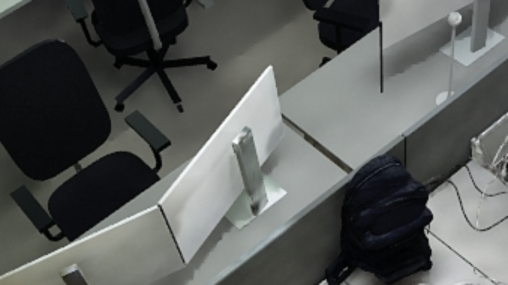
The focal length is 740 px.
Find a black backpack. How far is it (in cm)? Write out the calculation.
Position in the image: (393, 239)
Endpoints: (341, 221), (431, 221)
Apparent size = 431 − 341 = 90 px
Actual size ≈ 28.1 cm
Distance from the camera = focal length × actual size ÷ apparent size = 740 × 28.1 ÷ 90 = 231.0 cm
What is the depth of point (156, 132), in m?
3.15
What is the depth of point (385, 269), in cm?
244.5
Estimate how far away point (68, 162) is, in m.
3.27
